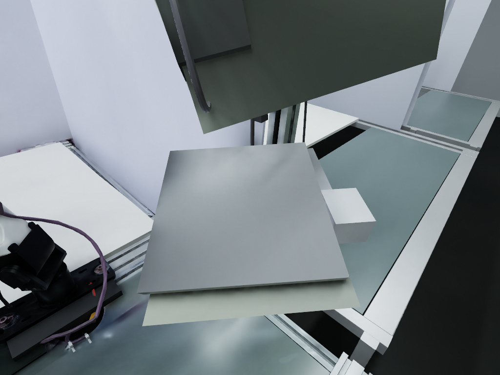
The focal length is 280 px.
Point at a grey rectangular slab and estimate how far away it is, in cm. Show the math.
Location: (267, 189)
Opposite edges: (153, 222), (327, 210)
Apparent size = √((327 - 153)² + (222 - 210)²) = 174 px
Real size ≈ 13.0 cm
Depth = focal length · real size / apparent size = 280 · 13.0 / 174 = 20.9 cm
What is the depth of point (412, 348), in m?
1.262
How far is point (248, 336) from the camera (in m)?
0.512
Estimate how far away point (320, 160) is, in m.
1.118
